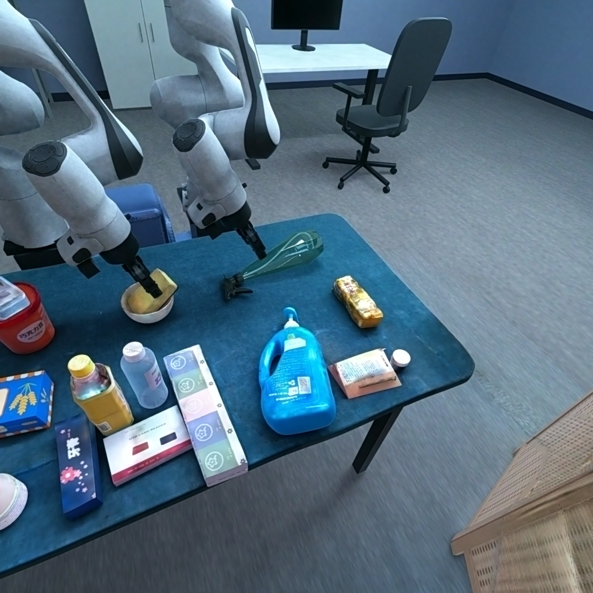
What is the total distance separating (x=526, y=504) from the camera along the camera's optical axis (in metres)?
0.859

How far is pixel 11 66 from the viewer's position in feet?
1.900

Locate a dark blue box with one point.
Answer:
[86,482]

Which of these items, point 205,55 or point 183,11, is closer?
point 183,11

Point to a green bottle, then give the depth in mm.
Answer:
(298,249), 972 mm

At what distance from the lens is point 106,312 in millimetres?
867

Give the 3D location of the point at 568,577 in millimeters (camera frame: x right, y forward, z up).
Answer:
(556, 730, -575)

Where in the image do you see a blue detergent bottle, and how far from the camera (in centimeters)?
(303,400), 65.3 centimeters

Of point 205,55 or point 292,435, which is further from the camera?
point 205,55

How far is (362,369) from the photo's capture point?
773mm

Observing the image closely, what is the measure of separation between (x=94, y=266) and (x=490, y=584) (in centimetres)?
127.5

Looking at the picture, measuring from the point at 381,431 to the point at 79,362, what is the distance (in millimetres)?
841

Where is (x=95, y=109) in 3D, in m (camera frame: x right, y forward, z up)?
(-0.344, 0.611, 0.321)

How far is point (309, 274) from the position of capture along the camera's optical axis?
3.354 ft

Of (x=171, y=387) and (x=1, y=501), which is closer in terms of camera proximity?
(x=1, y=501)

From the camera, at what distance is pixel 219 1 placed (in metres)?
0.635

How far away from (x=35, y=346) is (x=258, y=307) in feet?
1.618

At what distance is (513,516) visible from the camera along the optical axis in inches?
35.43

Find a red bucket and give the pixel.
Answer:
(42, 330)

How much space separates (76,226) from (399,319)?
73.7 centimetres

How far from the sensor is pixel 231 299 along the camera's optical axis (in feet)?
3.044
